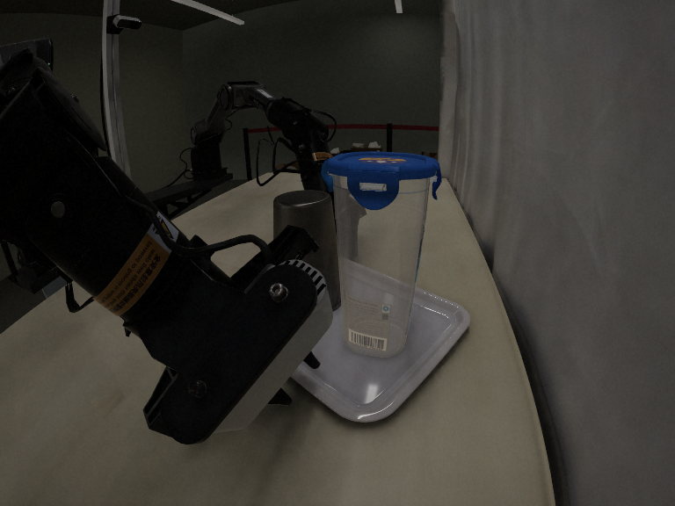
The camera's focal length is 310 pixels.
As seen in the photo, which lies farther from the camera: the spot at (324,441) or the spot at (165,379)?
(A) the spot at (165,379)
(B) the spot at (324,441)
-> B
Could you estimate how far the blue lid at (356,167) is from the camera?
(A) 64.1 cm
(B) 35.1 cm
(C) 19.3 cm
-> C
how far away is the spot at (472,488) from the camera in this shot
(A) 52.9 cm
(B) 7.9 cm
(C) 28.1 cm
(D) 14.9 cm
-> D
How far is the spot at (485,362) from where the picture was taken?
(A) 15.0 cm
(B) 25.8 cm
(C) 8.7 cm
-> B
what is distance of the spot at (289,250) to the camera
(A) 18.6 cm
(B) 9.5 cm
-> A
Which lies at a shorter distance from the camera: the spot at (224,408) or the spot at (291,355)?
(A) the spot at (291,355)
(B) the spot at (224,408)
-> B
